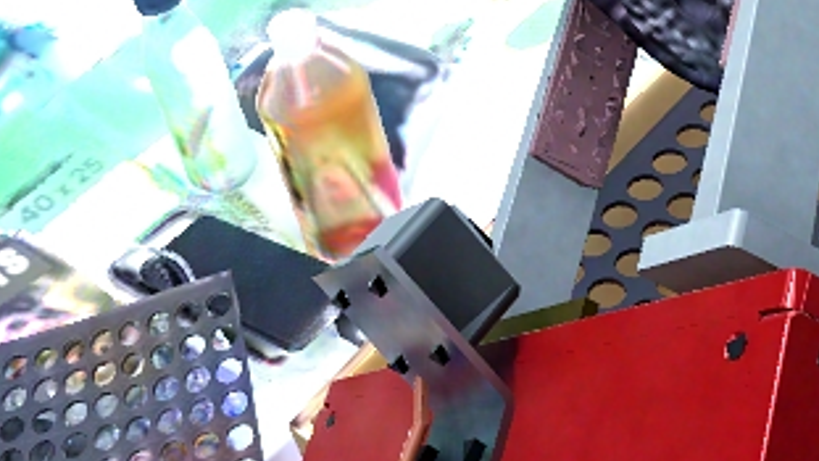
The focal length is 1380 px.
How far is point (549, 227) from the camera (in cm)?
30.6
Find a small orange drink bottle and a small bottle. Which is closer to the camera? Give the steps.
Small orange drink bottle: pixel (327, 143), depth ≈ 78.2 cm
Small bottle: pixel (211, 156), depth ≈ 90.5 cm
Depths: 78.2 < 90.5
Closer: small orange drink bottle
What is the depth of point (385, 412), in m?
0.281
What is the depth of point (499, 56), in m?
1.000
